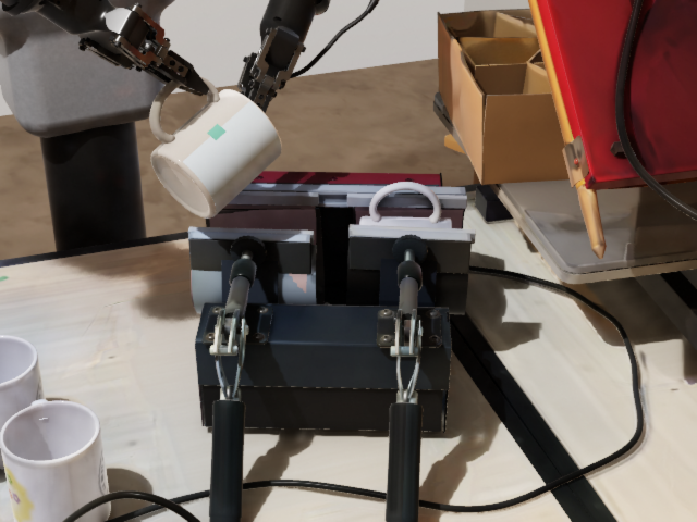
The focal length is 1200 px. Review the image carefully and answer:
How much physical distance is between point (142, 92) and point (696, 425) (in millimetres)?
817

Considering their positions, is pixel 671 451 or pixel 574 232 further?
pixel 574 232

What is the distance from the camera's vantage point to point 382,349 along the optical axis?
110.3 cm

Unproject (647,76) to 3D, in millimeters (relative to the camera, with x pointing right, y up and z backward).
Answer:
(281, 173, -1124)

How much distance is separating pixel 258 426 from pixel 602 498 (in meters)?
0.331

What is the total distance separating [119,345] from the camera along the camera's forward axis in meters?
1.294

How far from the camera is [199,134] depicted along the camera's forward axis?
3.649 ft

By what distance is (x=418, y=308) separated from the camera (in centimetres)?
115.3

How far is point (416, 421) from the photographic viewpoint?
104.9 cm

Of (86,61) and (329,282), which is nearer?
(329,282)

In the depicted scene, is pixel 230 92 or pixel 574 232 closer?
pixel 230 92

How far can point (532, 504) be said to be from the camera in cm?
108.3

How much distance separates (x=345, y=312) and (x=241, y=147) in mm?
186

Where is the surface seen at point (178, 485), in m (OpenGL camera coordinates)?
(-0.157, -0.207, -1.103)

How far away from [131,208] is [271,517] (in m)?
0.709

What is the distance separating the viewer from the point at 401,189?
4.103 feet

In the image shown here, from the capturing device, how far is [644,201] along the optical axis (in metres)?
1.318
